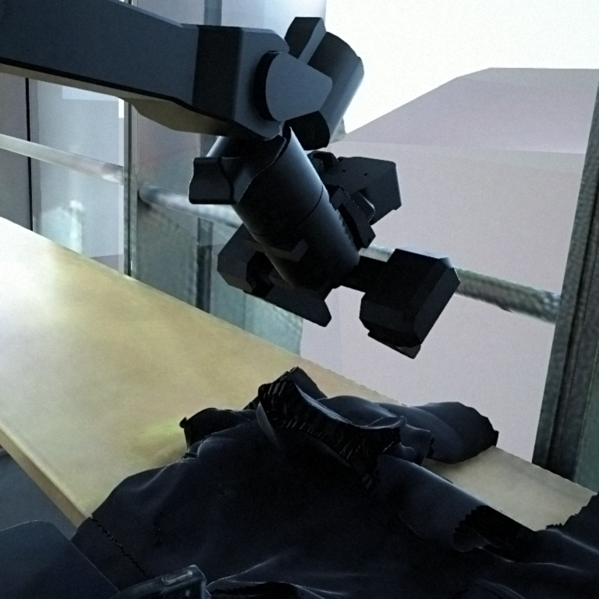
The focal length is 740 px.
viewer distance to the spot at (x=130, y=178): 63 inches
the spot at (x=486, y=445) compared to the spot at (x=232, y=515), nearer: the spot at (x=232, y=515)
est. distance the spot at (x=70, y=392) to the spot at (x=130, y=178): 30 inches
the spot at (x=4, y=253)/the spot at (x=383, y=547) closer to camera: the spot at (x=383, y=547)
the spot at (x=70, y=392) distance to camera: 38 inches
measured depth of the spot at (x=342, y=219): 19 inches
